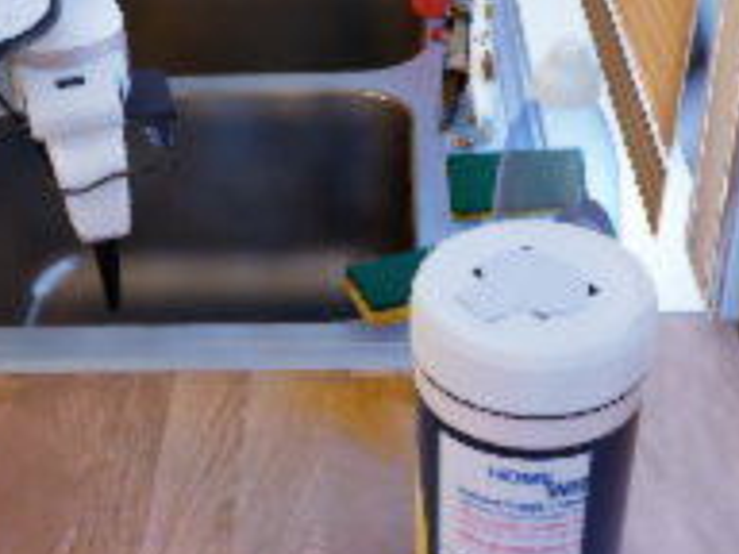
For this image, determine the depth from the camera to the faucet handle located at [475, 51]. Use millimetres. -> 1030 millimetres.
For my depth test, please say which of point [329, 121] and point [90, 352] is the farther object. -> Point [329, 121].
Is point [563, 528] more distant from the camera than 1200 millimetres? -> Nope.
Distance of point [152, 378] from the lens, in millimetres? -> 829 millimetres.
